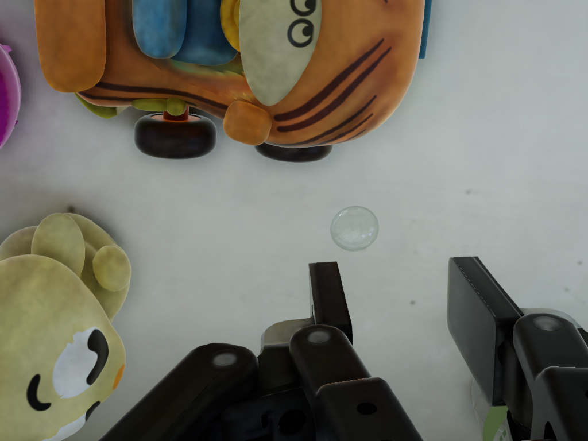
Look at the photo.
Query: Quick one: depth of the glass pebble at <355, 220>? Report lengths in inches. No need to be exact.
Result: 10
Query: What's the depth of the spot at pixel <519, 380> in this frame? Report lengths in inches. No need to be exact.
Result: 5
Query: distance from camera to the spot at pixel <576, 198>? Report lengths in inches. No need to be exact.
Result: 10
Query: So how far away from us is the spot at pixel <266, 320> in this picture? Report lengths in inches. No need to be exact.
Result: 11
Query: How far from the camera would you say the spot at pixel <364, 49> is? Report lengths in inches. No need to be exact.
Result: 7
Query: The spot at pixel <50, 275> — depth? Report lengths in inches. No need to be exact.
Result: 7
Query: how far is it the glass pebble at <355, 220> to the spot at pixel <266, 320>
Report lengths in inches. No need to be exact.
Result: 2
